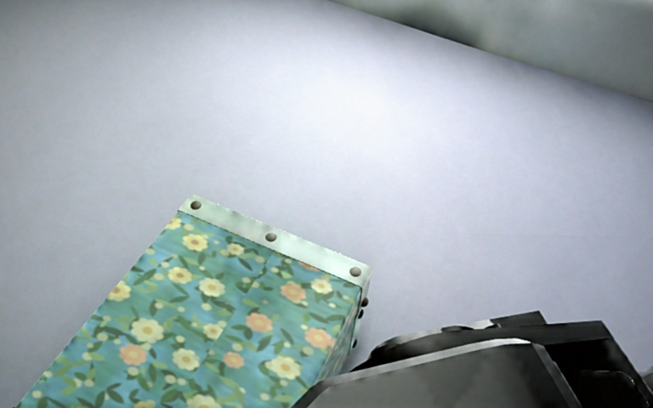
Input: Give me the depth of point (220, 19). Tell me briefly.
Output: Looks like 609 mm.
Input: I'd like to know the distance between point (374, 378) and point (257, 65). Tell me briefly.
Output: It comes to 511 mm.
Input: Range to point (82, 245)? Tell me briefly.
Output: 417 mm or so.
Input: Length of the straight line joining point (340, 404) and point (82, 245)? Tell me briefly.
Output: They're about 382 mm apart.
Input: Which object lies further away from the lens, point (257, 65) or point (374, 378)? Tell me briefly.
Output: Point (257, 65) lies farther out.
